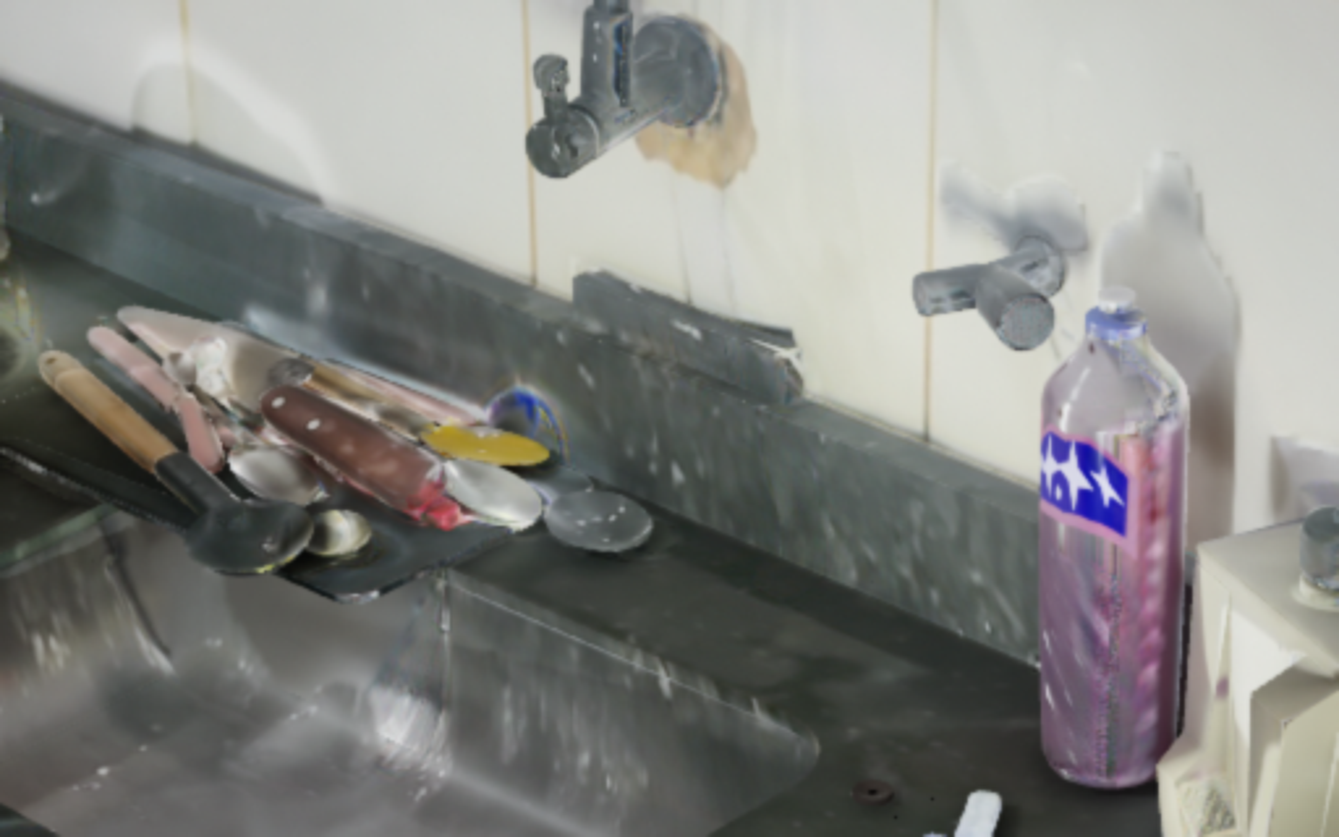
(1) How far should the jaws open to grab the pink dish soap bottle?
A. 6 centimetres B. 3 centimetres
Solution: A. 6 centimetres
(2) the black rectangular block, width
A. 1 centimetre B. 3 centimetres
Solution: B. 3 centimetres
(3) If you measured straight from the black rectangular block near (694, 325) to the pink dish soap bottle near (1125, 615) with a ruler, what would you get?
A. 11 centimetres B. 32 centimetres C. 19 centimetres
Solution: B. 32 centimetres
